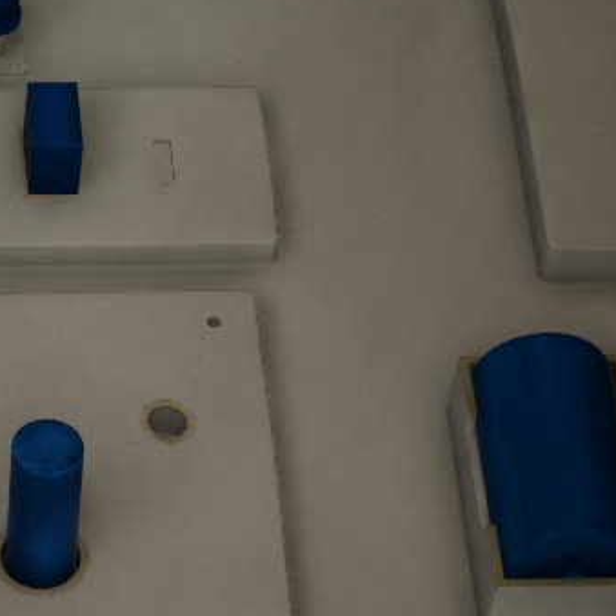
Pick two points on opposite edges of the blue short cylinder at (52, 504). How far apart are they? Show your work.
True span ~ 1.5 cm
Edge pixels: (9, 502), (79, 506)
Span in pixels = sqrt((79 - 9)**2 + (506 - 502)**2) = 70 px
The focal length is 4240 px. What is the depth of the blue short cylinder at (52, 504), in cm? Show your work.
Depth = focal length * true span / span in pixels = 4240 * 1.5 / 70 = 90.9 cm
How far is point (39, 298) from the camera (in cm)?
100.0
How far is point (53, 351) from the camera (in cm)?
99.1
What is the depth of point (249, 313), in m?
1.002
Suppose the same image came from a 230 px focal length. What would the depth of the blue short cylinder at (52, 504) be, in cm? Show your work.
Depth = focal length * true span / span in pixels = 230 * 1.5 / 70 = 4.9 cm
